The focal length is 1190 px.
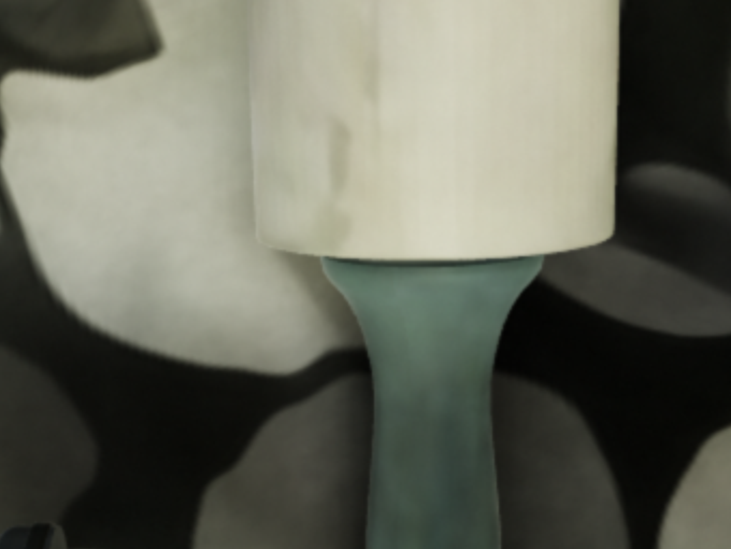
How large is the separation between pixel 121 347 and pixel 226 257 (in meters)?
0.026

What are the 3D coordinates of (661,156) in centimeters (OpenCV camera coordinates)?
(5.5, -2.2, 22.3)

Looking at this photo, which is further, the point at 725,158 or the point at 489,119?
the point at 725,158

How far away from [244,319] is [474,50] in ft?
0.236

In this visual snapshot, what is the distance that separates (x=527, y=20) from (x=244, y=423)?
0.295 feet

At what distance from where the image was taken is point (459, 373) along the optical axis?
206mm

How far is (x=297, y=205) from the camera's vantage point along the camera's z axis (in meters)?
0.190

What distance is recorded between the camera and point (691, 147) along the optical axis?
0.728 ft

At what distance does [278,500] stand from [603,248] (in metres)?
0.077

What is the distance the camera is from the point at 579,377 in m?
0.234

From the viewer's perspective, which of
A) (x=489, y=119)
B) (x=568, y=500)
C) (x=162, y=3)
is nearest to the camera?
(x=489, y=119)

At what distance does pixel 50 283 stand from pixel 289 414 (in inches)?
1.99

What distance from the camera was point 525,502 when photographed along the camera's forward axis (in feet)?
0.774

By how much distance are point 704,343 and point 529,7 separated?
0.273 ft

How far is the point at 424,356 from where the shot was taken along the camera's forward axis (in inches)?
8.03

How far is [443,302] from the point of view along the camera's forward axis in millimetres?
197

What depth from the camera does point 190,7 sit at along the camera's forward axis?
21.5 cm

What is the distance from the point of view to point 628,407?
23.3 centimetres

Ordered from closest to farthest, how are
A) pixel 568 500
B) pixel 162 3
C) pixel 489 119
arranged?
1. pixel 489 119
2. pixel 162 3
3. pixel 568 500

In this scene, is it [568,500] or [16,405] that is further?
[568,500]

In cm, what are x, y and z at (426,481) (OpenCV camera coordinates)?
(1.1, 3.7, 20.9)

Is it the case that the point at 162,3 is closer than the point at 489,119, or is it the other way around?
the point at 489,119

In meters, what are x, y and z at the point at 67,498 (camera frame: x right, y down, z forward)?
(-0.056, 0.042, 0.219)
